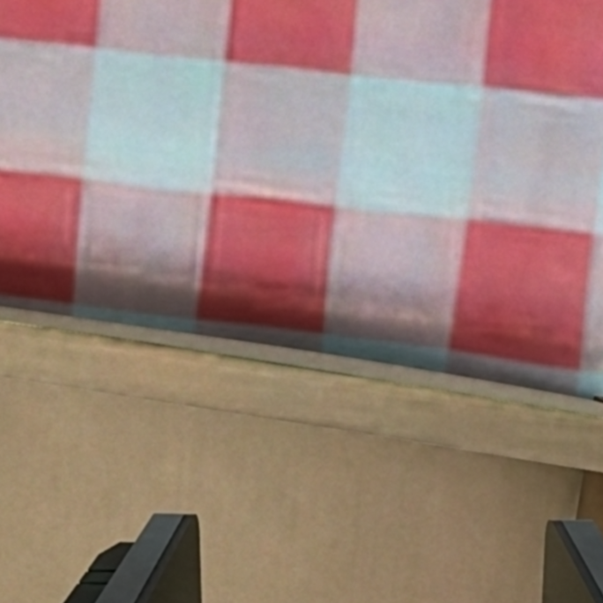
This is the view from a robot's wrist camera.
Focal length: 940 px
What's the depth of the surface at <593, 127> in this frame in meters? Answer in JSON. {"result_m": 0.290}
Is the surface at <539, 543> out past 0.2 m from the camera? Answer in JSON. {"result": true}
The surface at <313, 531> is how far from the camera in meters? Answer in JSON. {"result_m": 0.294}
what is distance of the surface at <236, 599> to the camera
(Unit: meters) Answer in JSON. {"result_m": 0.296}
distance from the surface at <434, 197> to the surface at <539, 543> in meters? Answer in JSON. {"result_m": 0.113}
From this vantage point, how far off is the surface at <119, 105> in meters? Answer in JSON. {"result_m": 0.301}
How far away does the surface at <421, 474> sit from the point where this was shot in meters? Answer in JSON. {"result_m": 0.291}
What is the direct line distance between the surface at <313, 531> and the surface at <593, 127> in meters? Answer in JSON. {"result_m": 0.153}
